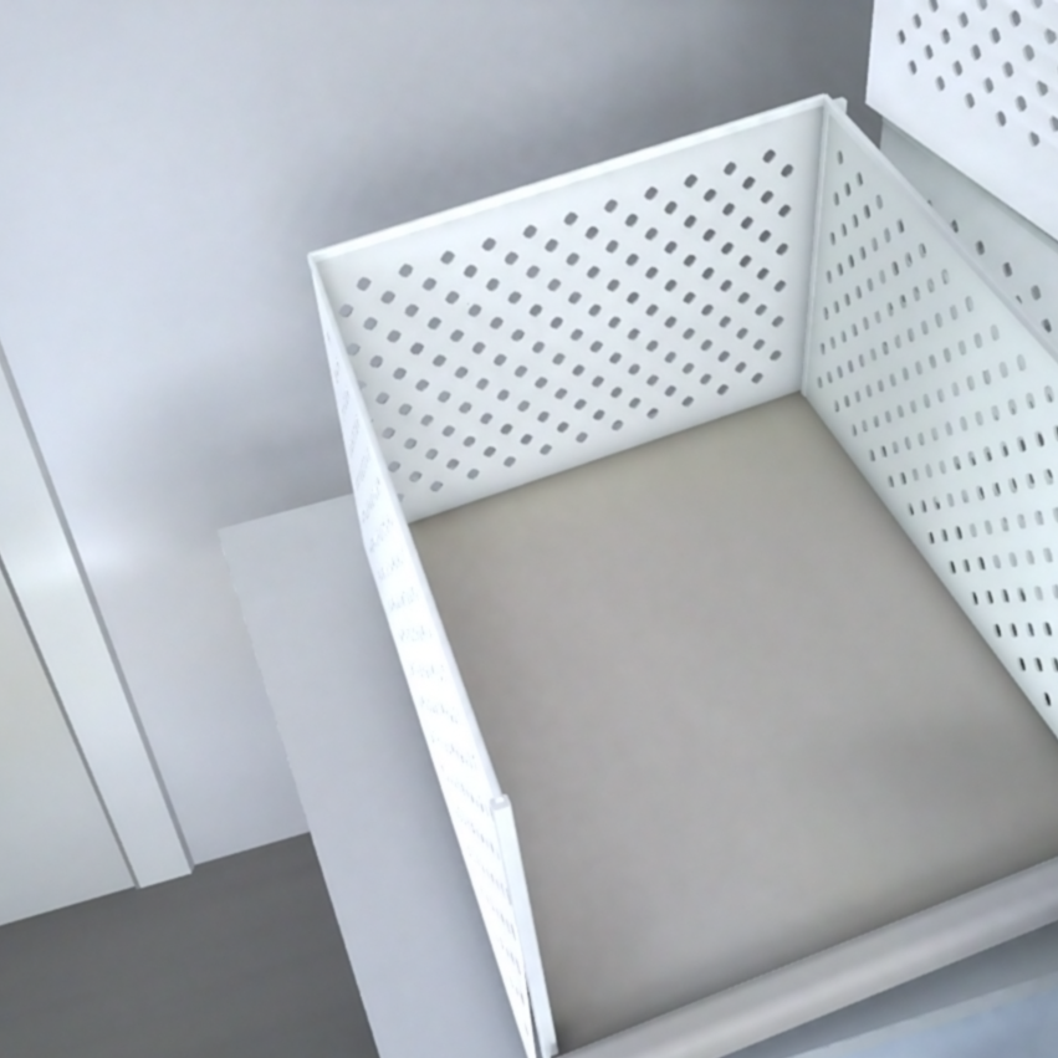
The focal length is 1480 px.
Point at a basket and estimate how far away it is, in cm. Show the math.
Position in the image: (786, 842)
Edges: (659, 144), (925, 973)
Apparent size = √((925 - 659)² + (973 - 144)²) = 871 px
Physical size ≈ 47.4 cm
Distance = focal length · physical size / apparent size = 1480 · 47.4 / 871 = 80.5 cm
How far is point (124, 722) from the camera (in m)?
1.504
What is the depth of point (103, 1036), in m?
1.554
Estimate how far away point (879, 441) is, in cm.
89.1
